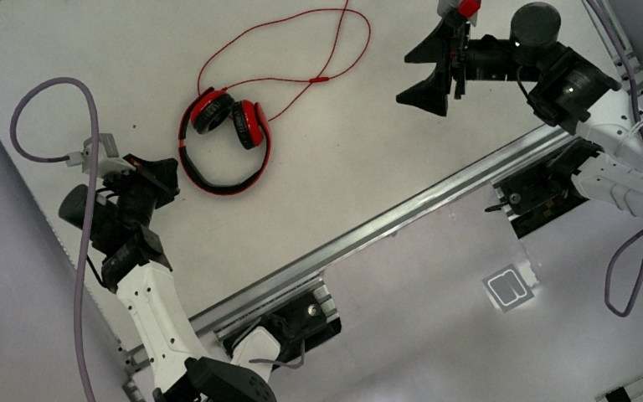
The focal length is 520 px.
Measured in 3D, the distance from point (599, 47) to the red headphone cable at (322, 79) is fifty-three centimetres.
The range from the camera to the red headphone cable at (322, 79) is ninety-nine centimetres.
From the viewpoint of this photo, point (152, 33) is ninety-nine centimetres away.
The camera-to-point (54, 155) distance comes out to one hundred centimetres.
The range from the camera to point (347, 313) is one hundred two centimetres.
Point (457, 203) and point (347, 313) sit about thirty centimetres from each other.
